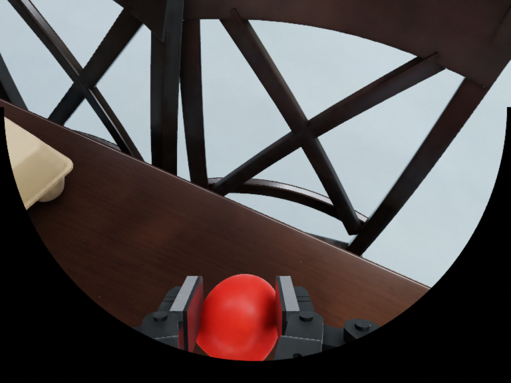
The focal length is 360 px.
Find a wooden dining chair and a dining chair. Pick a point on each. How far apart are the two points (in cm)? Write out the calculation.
Wooden dining chair: pixel (472, 26), depth ≈ 39.4 cm
Dining chair: pixel (162, 156), depth ≈ 55.1 cm
Gap in the image plane ≈ 39.6 cm
Depth gap = 55.1 − 39.4 = 15.7 cm
Straight-line distance = √(gap in the image plane² + depth gap²) = √(39.6² + 15.7²) = 42.6 cm
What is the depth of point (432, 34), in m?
0.416
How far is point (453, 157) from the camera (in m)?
1.429
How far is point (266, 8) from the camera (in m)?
0.440
